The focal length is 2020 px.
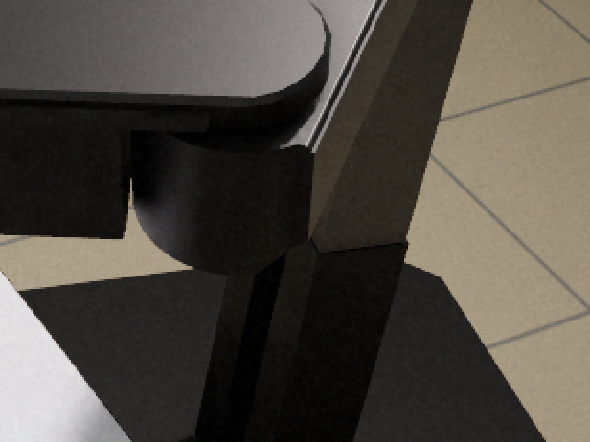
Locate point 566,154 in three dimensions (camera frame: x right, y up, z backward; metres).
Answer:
(0.372, 0.091, -2.831)

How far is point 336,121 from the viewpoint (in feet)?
2.961

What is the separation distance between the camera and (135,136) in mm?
909

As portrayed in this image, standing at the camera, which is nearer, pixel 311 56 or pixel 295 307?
pixel 311 56

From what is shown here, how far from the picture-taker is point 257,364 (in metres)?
1.815

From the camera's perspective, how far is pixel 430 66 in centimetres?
152.5

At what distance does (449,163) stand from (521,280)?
240 millimetres

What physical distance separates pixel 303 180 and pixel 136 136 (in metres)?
0.078

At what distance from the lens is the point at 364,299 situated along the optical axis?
1666 mm

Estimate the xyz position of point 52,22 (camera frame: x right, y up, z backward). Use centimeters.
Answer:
(-10.6, 8.8, -88.7)

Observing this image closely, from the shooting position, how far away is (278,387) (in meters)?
1.717

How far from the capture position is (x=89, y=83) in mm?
864

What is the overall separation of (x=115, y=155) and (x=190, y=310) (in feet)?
3.882

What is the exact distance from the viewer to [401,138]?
156.3 centimetres

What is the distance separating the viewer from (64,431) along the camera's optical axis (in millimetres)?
1108

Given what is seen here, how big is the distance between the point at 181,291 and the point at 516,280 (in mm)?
653

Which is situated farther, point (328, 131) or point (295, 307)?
point (295, 307)

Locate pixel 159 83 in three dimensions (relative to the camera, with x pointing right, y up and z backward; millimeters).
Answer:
(-58, 59, -866)

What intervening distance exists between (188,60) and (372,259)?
77.6 centimetres

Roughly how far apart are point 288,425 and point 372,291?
0.508 feet
